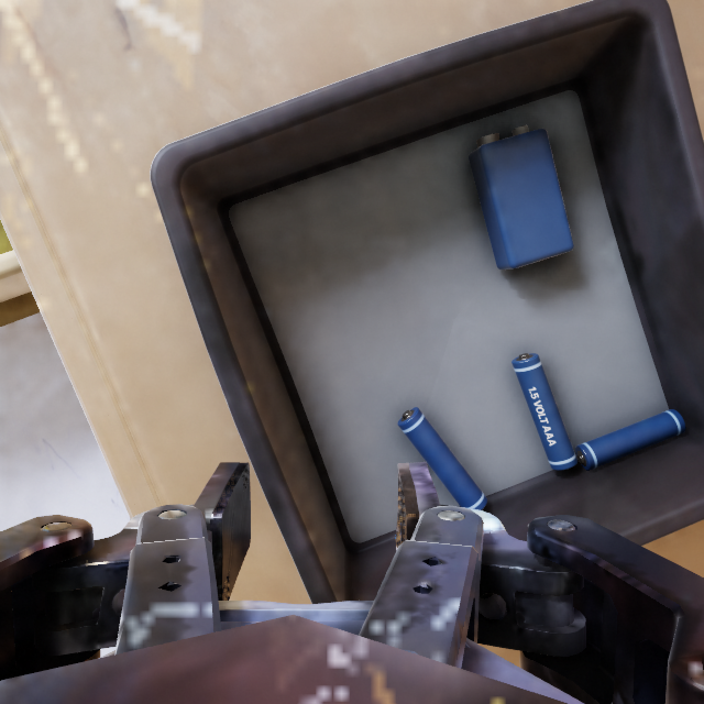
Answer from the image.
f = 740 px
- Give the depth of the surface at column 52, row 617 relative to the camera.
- Around 127 millimetres
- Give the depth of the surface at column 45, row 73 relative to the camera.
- Around 257 millimetres
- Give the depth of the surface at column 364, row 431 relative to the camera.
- Around 281 millimetres
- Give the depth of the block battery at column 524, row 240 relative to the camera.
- Around 264 millimetres
